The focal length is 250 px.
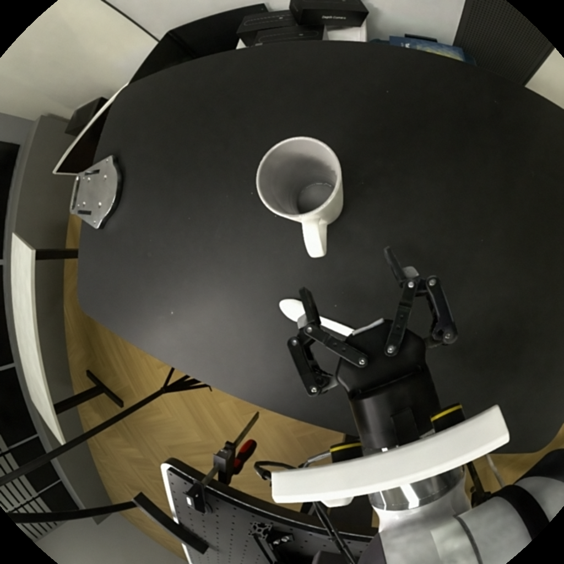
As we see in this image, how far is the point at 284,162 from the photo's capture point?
25.9 centimetres

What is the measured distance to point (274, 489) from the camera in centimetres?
11.0

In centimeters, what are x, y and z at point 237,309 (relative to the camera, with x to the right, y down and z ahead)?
(-7.2, 4.4, 39.9)

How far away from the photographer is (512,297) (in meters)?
0.26

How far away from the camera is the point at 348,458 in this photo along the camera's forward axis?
0.366 ft

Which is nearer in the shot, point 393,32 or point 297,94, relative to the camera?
point 297,94

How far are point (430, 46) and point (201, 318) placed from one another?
973mm

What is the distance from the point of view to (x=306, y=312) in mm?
233

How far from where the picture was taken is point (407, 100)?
0.921ft

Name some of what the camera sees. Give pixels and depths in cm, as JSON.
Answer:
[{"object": "white mug", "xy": [310, 185], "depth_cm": 33.8}, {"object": "black box", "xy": [248, 38], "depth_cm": 50.7}, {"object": "metal mounting plate", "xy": [91, 194], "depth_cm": 49.5}]

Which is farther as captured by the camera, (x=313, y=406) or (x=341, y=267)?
(x=313, y=406)

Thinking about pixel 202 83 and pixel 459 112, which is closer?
pixel 459 112

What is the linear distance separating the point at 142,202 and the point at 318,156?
396 mm

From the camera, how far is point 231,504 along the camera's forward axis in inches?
10.22

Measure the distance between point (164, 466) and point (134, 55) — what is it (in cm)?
162.7

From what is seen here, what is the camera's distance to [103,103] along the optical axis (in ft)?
3.44

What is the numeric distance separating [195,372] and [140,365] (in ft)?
4.92

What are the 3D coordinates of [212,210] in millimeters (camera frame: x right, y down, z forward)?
(-118, -121, 399)
